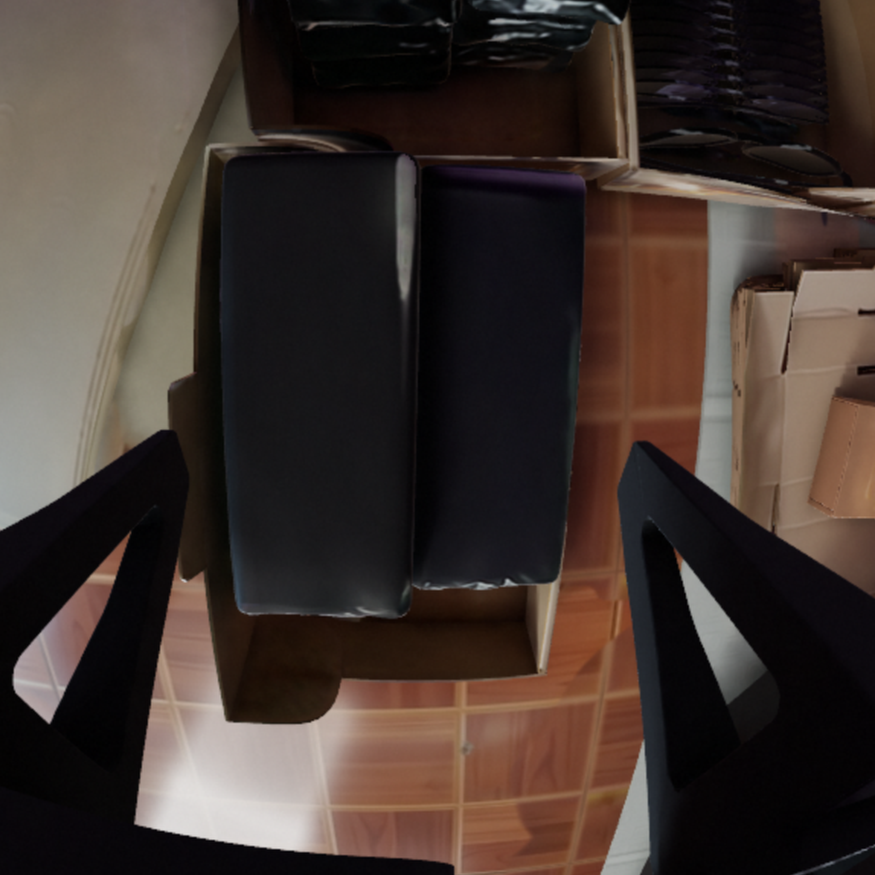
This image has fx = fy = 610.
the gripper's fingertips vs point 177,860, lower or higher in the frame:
higher
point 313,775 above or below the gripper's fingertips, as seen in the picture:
below
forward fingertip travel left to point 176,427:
7.4 centimetres
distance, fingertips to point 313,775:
38.9 centimetres
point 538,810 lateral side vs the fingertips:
right
